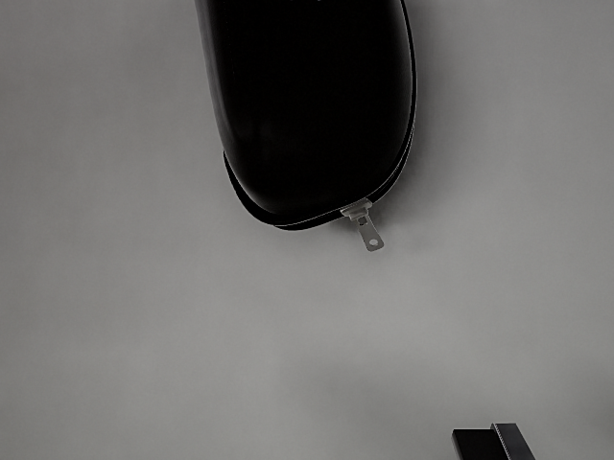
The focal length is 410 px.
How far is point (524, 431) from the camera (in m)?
0.131
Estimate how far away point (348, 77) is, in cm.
11.4
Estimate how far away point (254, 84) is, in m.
0.116
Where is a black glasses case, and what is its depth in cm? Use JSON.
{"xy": [283, 69], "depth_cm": 11.5}
